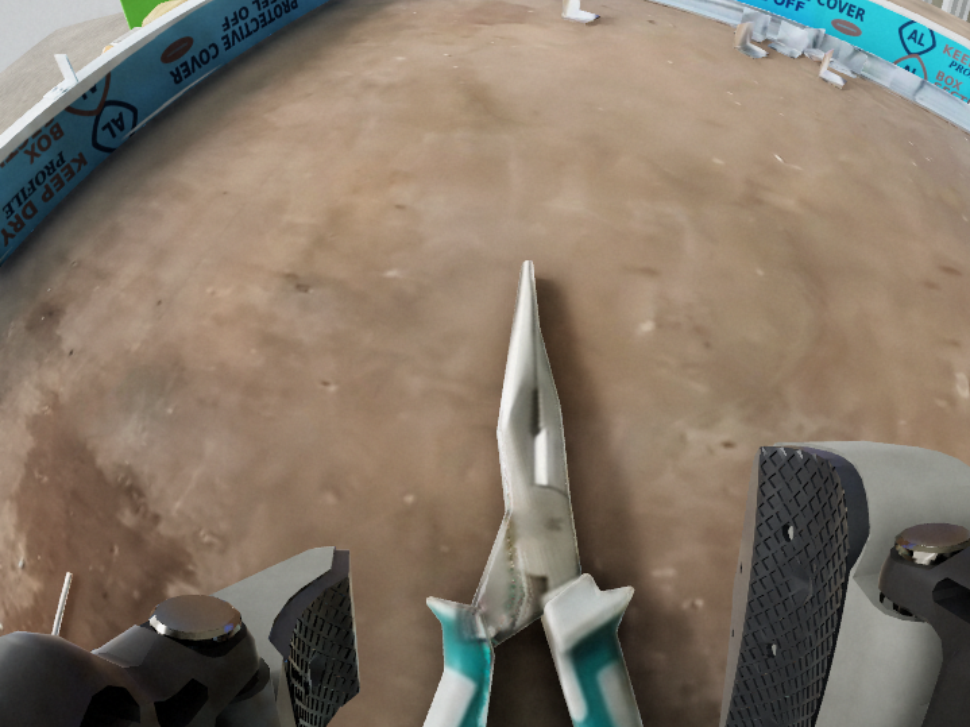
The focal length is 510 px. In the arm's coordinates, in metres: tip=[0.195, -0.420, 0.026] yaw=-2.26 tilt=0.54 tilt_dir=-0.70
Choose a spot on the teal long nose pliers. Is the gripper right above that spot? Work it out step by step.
Teal long nose pliers: pixel (510, 580)
Going straight down, the gripper lands at: (540, 597)
Offset right in the image ≈ -0.006 m
Offset up in the image ≈ 0.004 m
Image right, in the arm's axes = (cos(yaw), sin(yaw)) = (cos(-2.26), sin(-2.26)) = (-0.636, -0.772)
Image up, in the arm's axes = (-sin(yaw), cos(yaw)) = (0.772, -0.636)
Move = offset right * image right + offset up * image up = -0.006 * (-0.636, -0.772) + 0.004 * (0.772, -0.636) = (0.007, 0.002) m
Goal = tip + move = (0.195, -0.420) + (0.007, 0.002) = (0.202, -0.418) m
Distance to move = sqrt(0.007^2 + 0.002^2) = 0.007 m
Lined up (within 0.02 m)? 0.007 < 0.02, so yes
